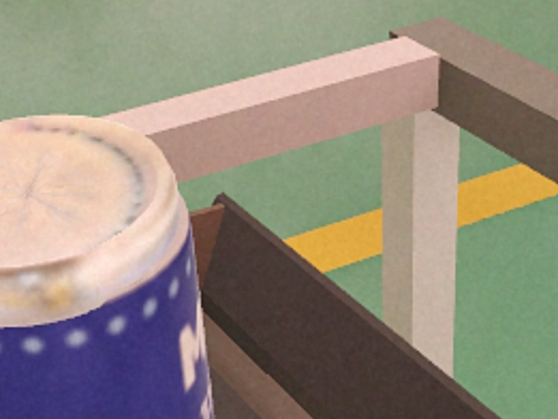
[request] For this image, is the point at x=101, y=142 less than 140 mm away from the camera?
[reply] no
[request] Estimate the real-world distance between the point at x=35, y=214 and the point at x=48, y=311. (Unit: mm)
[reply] 26 mm
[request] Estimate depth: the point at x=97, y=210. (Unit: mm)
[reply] 265 mm
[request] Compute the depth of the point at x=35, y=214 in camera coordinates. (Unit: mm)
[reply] 265 mm
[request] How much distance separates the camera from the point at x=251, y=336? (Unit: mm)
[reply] 420 mm
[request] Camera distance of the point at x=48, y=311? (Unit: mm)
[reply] 247 mm
